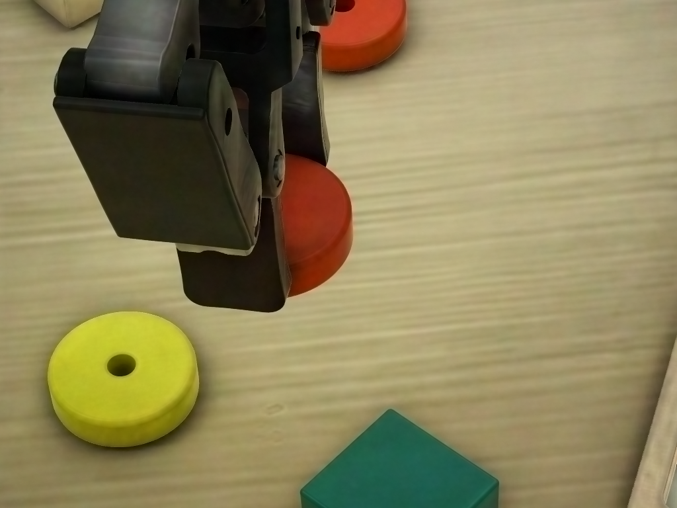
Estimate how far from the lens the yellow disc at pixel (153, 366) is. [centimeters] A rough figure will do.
54 cm.
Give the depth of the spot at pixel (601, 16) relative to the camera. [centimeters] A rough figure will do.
63 cm.
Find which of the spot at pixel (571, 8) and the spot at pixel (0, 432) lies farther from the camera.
The spot at pixel (571, 8).
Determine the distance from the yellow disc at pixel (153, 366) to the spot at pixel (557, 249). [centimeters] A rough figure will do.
11 cm.
